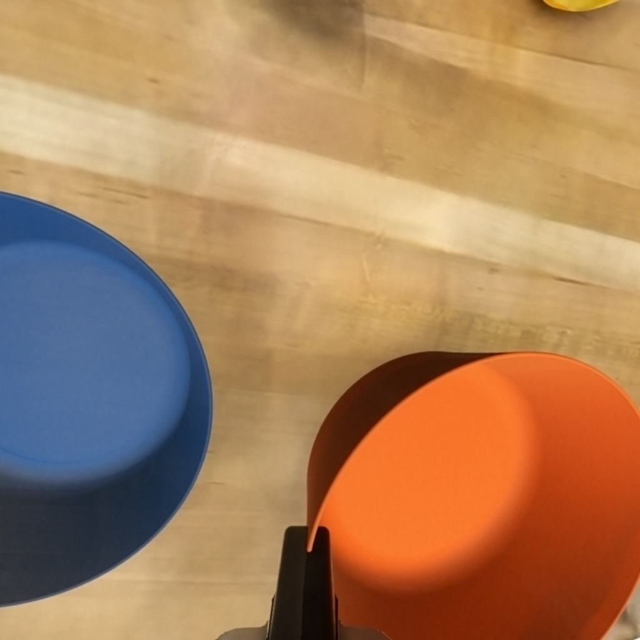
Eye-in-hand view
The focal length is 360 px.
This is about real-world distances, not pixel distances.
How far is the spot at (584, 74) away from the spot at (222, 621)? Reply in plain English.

About 317 mm, straight-line.

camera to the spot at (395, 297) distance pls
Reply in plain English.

Estimated at 171 mm.

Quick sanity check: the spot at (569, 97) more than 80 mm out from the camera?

yes

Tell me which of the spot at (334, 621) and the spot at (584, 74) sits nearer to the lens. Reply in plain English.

The spot at (334, 621).

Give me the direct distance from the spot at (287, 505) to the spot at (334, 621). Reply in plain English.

Looks like 106 mm.

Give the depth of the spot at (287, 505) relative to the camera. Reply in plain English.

It's roughly 176 mm from the lens.

